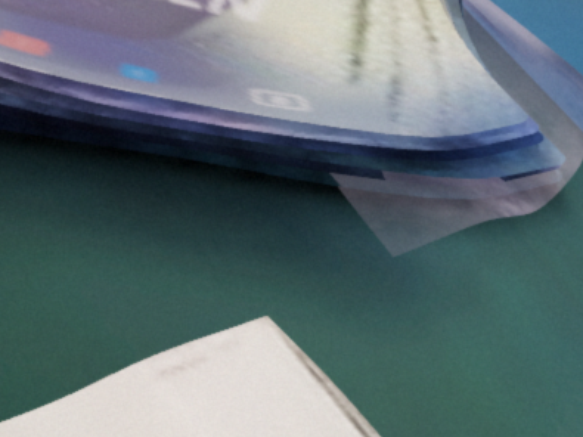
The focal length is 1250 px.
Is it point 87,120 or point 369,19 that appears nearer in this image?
point 87,120

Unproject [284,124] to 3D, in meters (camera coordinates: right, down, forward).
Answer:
(-0.002, -0.028, 0.370)

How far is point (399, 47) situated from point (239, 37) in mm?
53

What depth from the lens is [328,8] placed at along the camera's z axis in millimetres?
421

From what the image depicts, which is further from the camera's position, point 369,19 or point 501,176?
point 369,19

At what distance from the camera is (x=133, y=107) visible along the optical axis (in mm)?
363

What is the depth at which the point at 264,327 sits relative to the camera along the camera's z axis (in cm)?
33.8

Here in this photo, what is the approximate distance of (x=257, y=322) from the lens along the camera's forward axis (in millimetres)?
338

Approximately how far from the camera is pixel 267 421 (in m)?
0.312

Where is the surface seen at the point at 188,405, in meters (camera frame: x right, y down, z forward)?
(-0.026, 0.047, 0.312)

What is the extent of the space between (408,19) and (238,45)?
63 mm

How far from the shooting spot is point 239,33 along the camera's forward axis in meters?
0.402

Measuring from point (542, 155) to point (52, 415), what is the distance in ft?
0.595

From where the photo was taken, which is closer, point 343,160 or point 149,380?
point 149,380

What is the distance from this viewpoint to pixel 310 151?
14.73 inches

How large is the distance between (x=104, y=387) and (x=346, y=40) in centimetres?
15.4

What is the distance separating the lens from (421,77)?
40.2cm

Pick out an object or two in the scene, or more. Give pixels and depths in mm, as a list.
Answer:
- small white paper slip [214, 399]: 315 mm
